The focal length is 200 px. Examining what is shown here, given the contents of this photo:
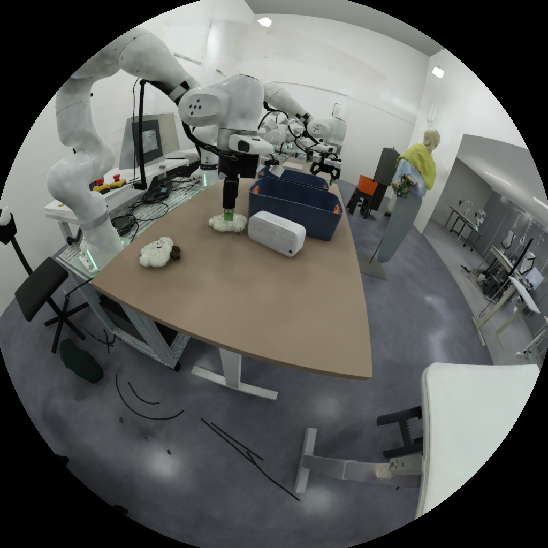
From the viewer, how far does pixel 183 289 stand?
1.108ft

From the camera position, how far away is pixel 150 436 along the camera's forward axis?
634mm

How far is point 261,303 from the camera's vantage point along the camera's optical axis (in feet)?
1.143

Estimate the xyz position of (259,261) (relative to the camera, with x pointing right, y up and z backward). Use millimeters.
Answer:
(-32, 28, -433)

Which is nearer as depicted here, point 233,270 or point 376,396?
point 233,270

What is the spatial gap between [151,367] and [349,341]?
3.863ft

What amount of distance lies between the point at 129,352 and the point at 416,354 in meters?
2.220

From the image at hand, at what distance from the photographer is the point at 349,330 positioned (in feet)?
1.086

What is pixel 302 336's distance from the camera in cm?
31.0

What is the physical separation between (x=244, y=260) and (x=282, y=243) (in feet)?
0.317

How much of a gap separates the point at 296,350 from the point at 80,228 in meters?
0.820

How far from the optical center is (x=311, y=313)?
34.9 cm

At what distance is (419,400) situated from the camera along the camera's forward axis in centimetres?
97.2

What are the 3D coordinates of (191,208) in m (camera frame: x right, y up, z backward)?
(-0.272, 0.215, -0.579)

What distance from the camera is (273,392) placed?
0.942m

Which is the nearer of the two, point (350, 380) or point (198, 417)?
point (198, 417)
